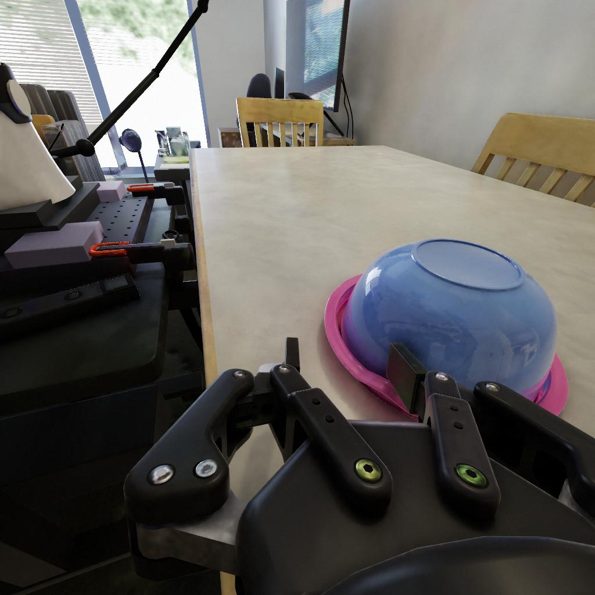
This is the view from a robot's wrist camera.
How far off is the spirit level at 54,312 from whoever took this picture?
Looking through the camera, the spirit level at 54,312 is about 0.259 metres away.
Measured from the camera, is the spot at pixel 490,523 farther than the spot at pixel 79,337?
no
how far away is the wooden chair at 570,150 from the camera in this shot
From the lens, the wooden chair at 570,150 is about 0.624 metres away.
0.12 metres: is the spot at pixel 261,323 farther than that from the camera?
yes
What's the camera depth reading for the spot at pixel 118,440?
The spot at pixel 118,440 is at a depth of 0.662 metres.
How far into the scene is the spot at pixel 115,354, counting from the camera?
The spot at pixel 115,354 has a depth from the camera of 0.241 metres.
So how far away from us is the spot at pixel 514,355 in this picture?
From the lens, the spot at pixel 514,355 is about 0.152 metres away.
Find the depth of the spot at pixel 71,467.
By my estimate, the spot at pixel 71,467 is 0.616 metres from the camera.
